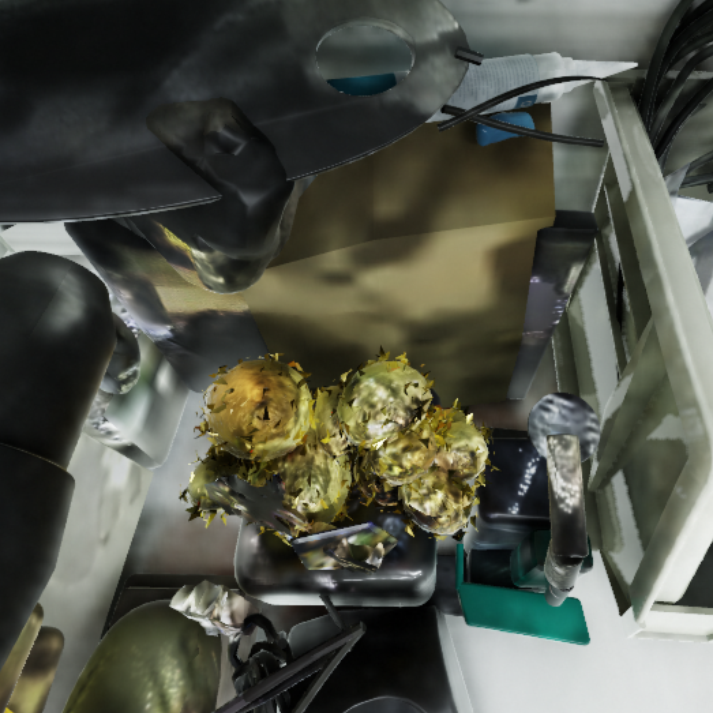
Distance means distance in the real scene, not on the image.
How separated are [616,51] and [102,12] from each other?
0.255 meters

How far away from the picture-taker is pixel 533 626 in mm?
232

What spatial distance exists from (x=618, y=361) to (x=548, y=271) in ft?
0.210

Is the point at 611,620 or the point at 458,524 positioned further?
the point at 611,620

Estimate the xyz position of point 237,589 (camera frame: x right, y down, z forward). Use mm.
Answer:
(-57, 118, 277)

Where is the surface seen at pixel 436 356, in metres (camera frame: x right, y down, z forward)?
(0.050, -0.001, 0.288)

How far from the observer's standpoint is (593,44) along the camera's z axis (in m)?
0.249

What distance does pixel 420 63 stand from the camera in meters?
0.195

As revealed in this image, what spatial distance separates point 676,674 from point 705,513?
0.153m

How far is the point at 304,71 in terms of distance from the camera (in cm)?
18.7

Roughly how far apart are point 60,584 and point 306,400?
5.91 inches

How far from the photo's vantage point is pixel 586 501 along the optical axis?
0.293 meters

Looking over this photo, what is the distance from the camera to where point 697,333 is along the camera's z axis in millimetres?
165

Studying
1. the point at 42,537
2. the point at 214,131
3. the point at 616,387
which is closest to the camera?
the point at 42,537

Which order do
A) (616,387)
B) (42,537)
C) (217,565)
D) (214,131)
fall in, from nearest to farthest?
(42,537) < (214,131) < (616,387) < (217,565)

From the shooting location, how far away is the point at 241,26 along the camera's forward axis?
181 mm

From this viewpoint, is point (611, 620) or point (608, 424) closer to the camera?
point (608, 424)

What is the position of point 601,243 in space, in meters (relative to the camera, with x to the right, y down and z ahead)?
(0.156, -0.071, 0.287)

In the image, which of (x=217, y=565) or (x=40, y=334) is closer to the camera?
(x=40, y=334)

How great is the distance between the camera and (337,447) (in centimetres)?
20.4

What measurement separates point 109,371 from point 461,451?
0.183m

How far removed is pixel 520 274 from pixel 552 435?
82mm

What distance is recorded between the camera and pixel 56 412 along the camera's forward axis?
5.61 inches
